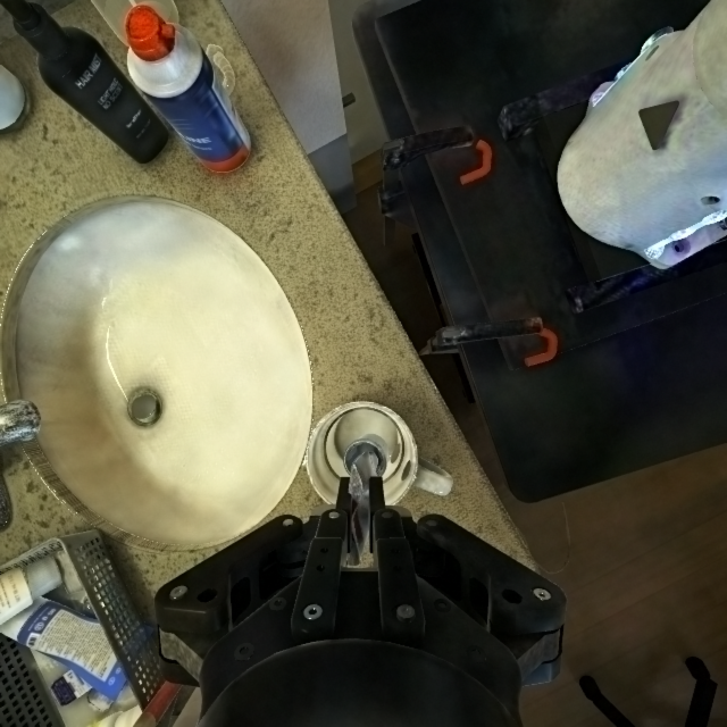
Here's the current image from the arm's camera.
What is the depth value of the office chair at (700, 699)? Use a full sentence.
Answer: The photo places the office chair at (700, 699) at a depth of 1.141 m.
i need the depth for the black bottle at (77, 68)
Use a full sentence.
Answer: The photo places the black bottle at (77, 68) at a depth of 0.317 m.
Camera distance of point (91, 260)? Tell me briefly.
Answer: The distance from the camera to point (91, 260) is 0.510 m.
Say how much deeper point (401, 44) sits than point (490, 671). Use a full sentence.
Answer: How much farther point (401, 44) is than point (490, 671) from the camera: 0.326 m.
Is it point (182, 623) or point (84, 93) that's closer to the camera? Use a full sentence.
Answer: When point (182, 623) and point (84, 93) are compared by distance to the camera, the closer is point (182, 623).
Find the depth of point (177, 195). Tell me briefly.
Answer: The camera's distance to point (177, 195) comes out to 0.436 m.
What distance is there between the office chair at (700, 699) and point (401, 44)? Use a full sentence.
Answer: The actual distance between the office chair at (700, 699) and point (401, 44) is close to 1.834 m.
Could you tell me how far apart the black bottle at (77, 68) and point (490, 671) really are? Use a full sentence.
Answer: The black bottle at (77, 68) and point (490, 671) sit about 0.479 m from each other.
